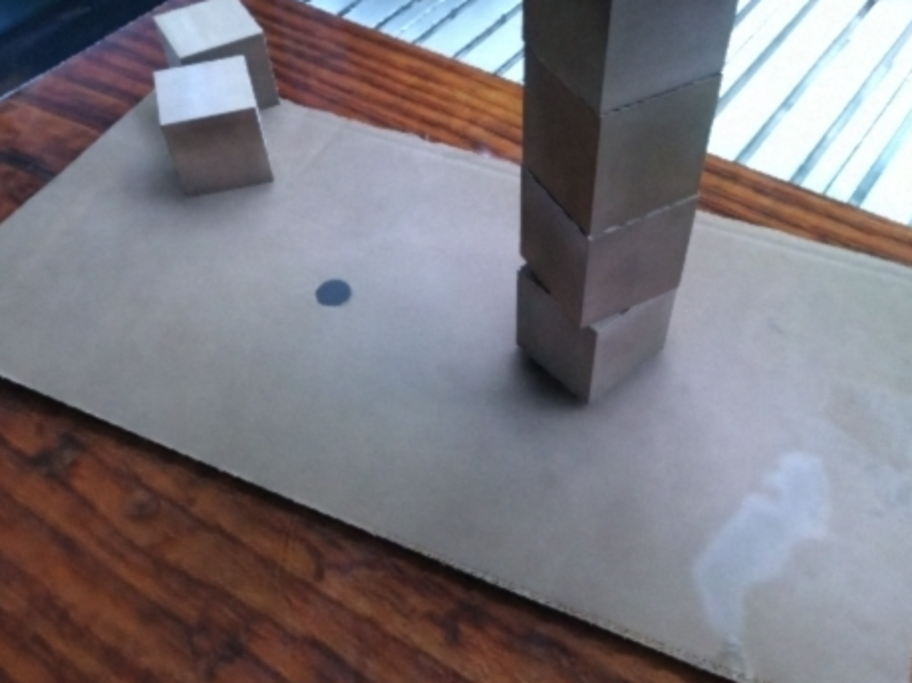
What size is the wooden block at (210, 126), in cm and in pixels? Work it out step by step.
True span ~ 8.2 cm
Opposite edges: (197, 63), (225, 190)
Span in pixels = sqrt((225 - 197)**2 + (190 - 63)**2) = 130 px
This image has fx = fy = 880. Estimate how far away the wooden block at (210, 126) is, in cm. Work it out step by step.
Depth = focal length * true span / span in pixels = 880 * 8.2 / 130 = 55.5 cm
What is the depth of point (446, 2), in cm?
74.6
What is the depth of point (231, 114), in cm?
54.9
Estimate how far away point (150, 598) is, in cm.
42.4
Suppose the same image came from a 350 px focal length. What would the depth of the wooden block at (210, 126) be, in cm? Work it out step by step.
Depth = focal length * true span / span in pixels = 350 * 8.2 / 130 = 22.1 cm
